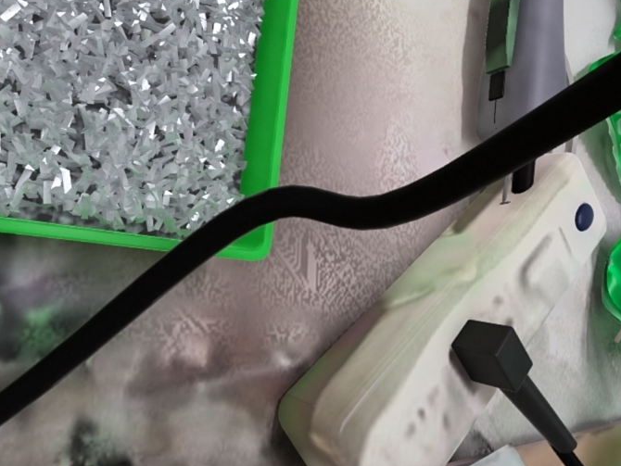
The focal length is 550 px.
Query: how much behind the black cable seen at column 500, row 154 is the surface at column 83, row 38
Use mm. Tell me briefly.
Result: Around 63 millimetres deeper.
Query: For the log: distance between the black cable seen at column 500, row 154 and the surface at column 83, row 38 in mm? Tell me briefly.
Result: Best guess: 119 millimetres.
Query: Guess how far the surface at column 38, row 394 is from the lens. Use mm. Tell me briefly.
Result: 136 millimetres from the camera.
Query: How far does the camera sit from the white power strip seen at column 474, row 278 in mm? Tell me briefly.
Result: Roughly 222 millimetres from the viewpoint.
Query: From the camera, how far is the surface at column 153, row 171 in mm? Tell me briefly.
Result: 155 millimetres.
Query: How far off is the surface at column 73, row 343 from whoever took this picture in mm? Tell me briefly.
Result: Roughly 131 millimetres from the viewpoint.
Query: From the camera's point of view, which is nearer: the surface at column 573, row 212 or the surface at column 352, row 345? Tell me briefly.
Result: The surface at column 352, row 345 is the nearer one.
